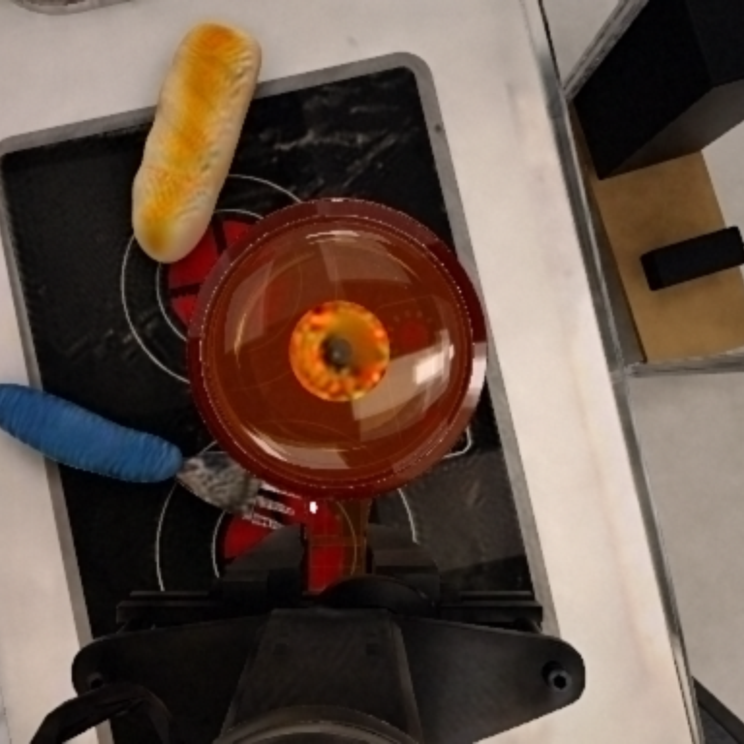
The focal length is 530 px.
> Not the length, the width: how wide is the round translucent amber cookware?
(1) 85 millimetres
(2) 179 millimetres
1
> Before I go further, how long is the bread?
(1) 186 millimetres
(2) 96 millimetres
2
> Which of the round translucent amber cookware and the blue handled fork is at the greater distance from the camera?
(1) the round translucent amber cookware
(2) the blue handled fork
2
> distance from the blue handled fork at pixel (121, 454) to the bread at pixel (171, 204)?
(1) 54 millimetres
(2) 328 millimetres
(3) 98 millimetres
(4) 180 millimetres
3
